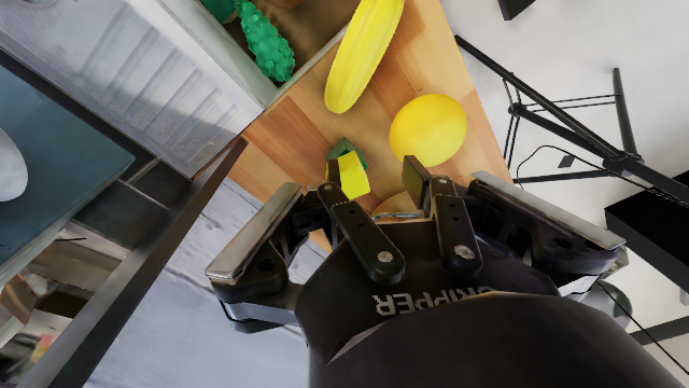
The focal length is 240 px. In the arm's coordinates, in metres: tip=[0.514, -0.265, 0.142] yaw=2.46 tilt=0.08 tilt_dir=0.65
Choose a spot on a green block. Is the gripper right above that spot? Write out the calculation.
Green block: at (342, 150)
Going straight down, the gripper lands at: (358, 127)
Error right in the picture ≈ -0.018 m
Error up in the picture ≈ -0.012 m
Picture right, in the arm's axes = (cos(yaw), sin(yaw)) = (cos(2.46), sin(2.46)) = (-0.777, 0.630)
Picture up, in the arm's axes = (-sin(yaw), cos(yaw)) = (-0.630, -0.777)
Move = error right · picture right + error up · picture up = -0.018 · (-0.777, 0.630) + (-0.012) · (-0.630, -0.777) = (0.022, -0.002) m
New position = tip + move = (0.514, -0.265) + (0.022, -0.002) = (0.536, -0.267) m
Length of the move = √(0.022² + (-0.002)²) = 0.022 m
Lined up (within 0.02 m)? 0.022 ≥ 0.02, so no
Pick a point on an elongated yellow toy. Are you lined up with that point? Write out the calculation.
Elongated yellow toy: at (377, 25)
Going straight down, the gripper lands at: (358, 127)
Error right in the picture ≈ 0.007 m
Error up in the picture ≈ 0.082 m
Picture right, in the arm's axes = (cos(yaw), sin(yaw)) = (cos(2.46), sin(2.46)) = (-0.777, 0.630)
Picture up, in the arm's axes = (-sin(yaw), cos(yaw)) = (-0.630, -0.777)
Move = error right · picture right + error up · picture up = 0.007 · (-0.777, 0.630) + 0.082 · (-0.630, -0.777) = (-0.057, -0.059) m
New position = tip + move = (0.514, -0.265) + (-0.057, -0.059) = (0.457, -0.324) m
Length of the move = √((-0.057)² + (-0.059)²) = 0.082 m
Lined up (within 0.02 m)? 0.082 ≥ 0.02, so no
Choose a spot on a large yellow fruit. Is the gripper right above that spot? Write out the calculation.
Large yellow fruit: at (437, 124)
Going straight down, the gripper lands at: (358, 127)
Error right in the picture ≈ 0.054 m
Error up in the picture ≈ 0.019 m
Picture right, in the arm's axes = (cos(yaw), sin(yaw)) = (cos(2.46), sin(2.46)) = (-0.777, 0.630)
Picture up, in the arm's axes = (-sin(yaw), cos(yaw)) = (-0.630, -0.777)
Move = error right · picture right + error up · picture up = 0.054 · (-0.777, 0.630) + 0.019 · (-0.630, -0.777) = (-0.054, 0.019) m
New position = tip + move = (0.514, -0.265) + (-0.054, 0.019) = (0.460, -0.246) m
Length of the move = √((-0.054)² + 0.019²) = 0.057 m
Lined up (within 0.02 m)? 0.057 ≥ 0.02, so no
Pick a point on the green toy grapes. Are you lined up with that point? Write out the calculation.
Green toy grapes: at (275, 65)
Going straight down, the gripper lands at: (358, 127)
Error right in the picture ≈ -0.084 m
Error up in the picture ≈ 0.048 m
Picture right, in the arm's axes = (cos(yaw), sin(yaw)) = (cos(2.46), sin(2.46)) = (-0.777, 0.630)
Picture up, in the arm's axes = (-sin(yaw), cos(yaw)) = (-0.630, -0.777)
Move = error right · picture right + error up · picture up = -0.084 · (-0.777, 0.630) + 0.048 · (-0.630, -0.777) = (0.035, -0.090) m
New position = tip + move = (0.514, -0.265) + (0.035, -0.090) = (0.549, -0.355) m
Length of the move = √(0.035² + (-0.090)²) = 0.097 m
Lined up (within 0.02 m)? 0.097 ≥ 0.02, so no
